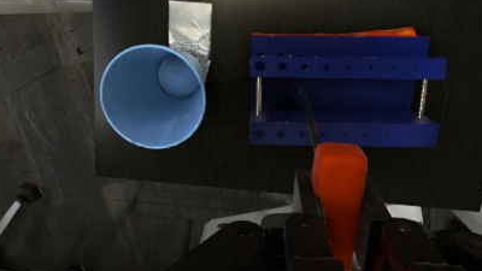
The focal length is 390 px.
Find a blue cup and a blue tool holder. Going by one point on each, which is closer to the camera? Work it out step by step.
Blue cup: at (140, 82), depth ≈ 41.2 cm
Blue tool holder: at (364, 83), depth ≈ 46.0 cm
Compare the depths: 41.2 < 46.0
Answer: blue cup
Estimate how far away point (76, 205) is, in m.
1.574
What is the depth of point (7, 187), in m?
1.558
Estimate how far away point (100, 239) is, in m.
1.615
